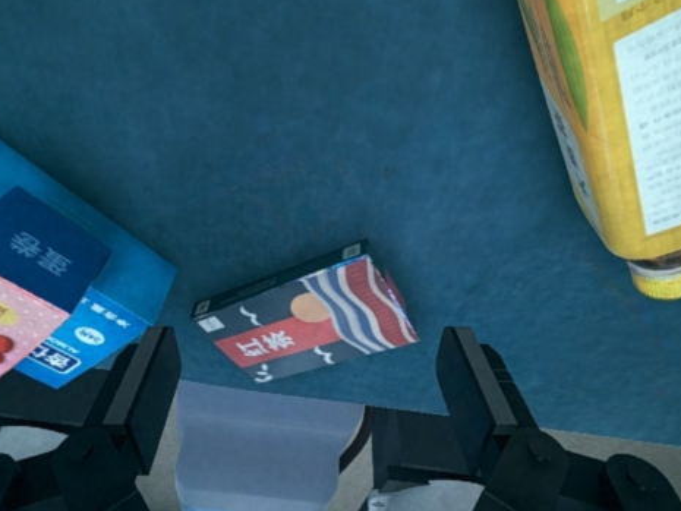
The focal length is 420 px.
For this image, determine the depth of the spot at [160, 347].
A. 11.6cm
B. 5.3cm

A

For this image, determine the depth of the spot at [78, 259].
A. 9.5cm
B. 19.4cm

B

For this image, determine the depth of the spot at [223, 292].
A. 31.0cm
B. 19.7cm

A

